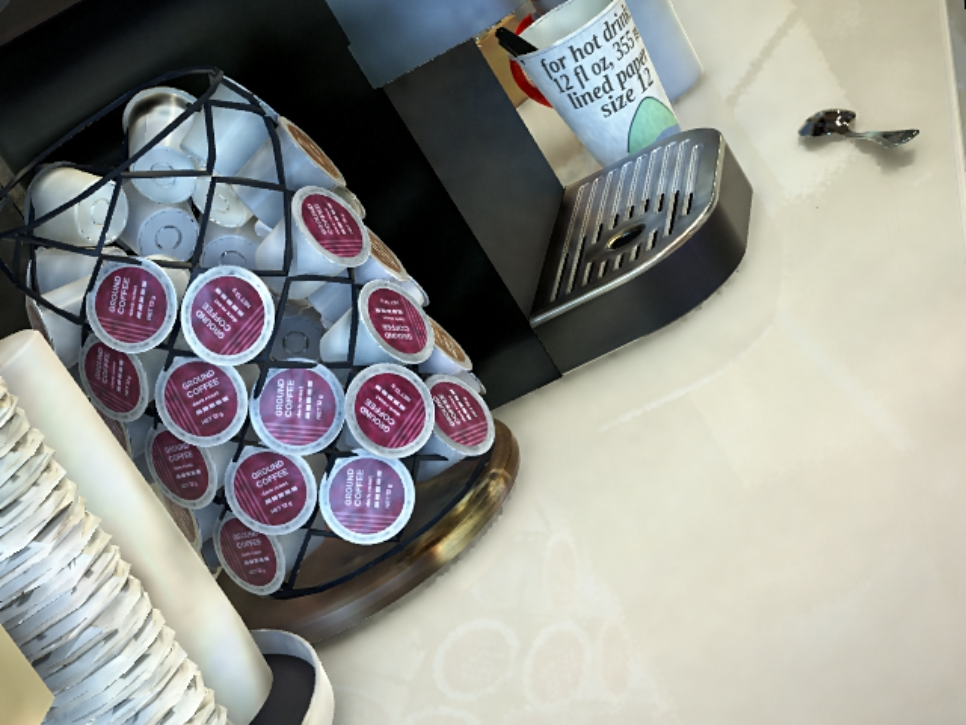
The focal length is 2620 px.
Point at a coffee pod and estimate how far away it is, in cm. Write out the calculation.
Pixel: (387, 410)
Edges: (380, 457), (398, 365)
Size in the image = √((398 − 380)² + (457 − 365)²) = 94 px
Physical size ≈ 5.0 cm
Depth = focal length × physical size ÷ size in the image = 2620 × 5.0 ÷ 94 = 139.4 cm
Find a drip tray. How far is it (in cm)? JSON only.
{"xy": [667, 198], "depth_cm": 156.8}
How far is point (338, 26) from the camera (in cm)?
145.3
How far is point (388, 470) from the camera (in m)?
1.377
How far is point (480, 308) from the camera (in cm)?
151.9
